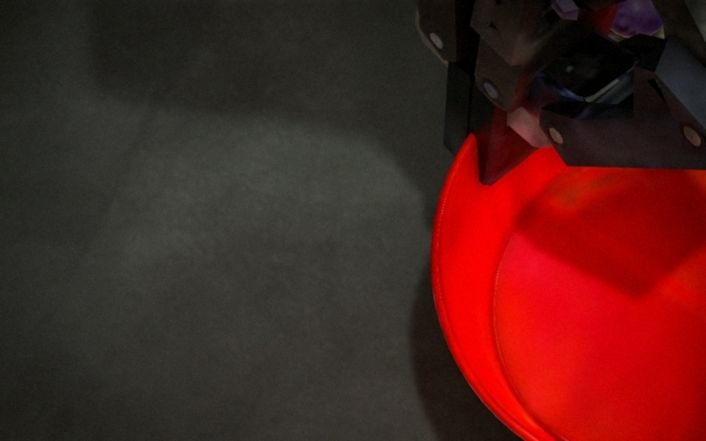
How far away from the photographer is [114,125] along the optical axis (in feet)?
2.063

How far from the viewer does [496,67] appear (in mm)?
486

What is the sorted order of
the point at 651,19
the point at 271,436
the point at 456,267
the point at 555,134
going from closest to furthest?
the point at 555,134
the point at 456,267
the point at 271,436
the point at 651,19

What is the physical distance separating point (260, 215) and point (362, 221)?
0.025m

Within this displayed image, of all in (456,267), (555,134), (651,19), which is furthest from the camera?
(651,19)

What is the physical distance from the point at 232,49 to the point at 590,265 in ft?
0.394

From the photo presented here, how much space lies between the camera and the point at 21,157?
62.8cm

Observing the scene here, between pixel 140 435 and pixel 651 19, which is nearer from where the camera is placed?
pixel 140 435

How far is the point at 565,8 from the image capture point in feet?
1.499

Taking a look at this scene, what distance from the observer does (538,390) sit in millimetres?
556

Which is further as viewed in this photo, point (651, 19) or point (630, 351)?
point (651, 19)

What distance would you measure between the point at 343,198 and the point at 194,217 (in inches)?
1.44

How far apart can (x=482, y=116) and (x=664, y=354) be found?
0.259 ft

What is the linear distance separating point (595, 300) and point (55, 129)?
0.150m

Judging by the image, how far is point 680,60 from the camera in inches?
17.27

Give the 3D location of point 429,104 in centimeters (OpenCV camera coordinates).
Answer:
(1.9, -2.8, 62.5)

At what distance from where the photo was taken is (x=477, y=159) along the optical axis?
0.527 metres

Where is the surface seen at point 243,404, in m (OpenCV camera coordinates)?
(-0.026, 0.044, 0.609)

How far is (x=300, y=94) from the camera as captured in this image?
2.059 feet

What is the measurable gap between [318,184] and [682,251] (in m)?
0.102

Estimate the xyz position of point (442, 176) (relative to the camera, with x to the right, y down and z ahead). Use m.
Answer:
(0.022, -0.011, 0.620)

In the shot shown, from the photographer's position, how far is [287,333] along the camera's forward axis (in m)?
0.613

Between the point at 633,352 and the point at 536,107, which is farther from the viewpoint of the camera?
the point at 633,352
